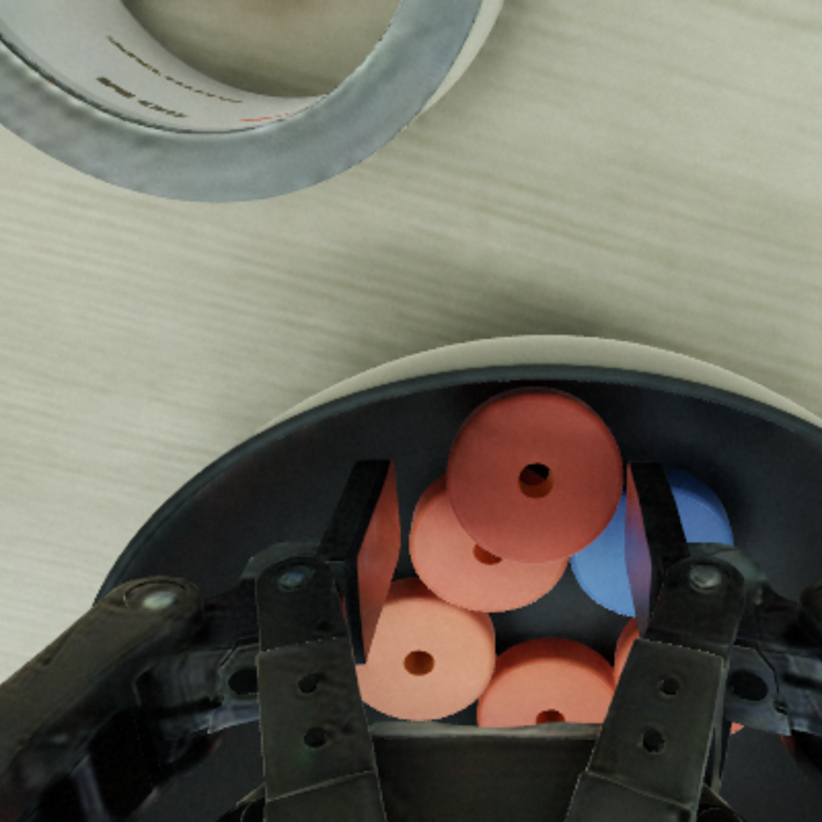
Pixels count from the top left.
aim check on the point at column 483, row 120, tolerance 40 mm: no
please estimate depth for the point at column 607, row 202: 184 mm
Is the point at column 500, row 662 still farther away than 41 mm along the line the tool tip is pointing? no
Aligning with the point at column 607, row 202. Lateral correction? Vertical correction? 19 mm to the right, then 53 mm up
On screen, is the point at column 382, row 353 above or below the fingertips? above
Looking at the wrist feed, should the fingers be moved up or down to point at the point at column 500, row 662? down
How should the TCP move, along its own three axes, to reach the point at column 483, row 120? 5 mm to the left, then 70 mm up, then 27 mm forward
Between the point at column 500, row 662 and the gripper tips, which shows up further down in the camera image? the point at column 500, row 662
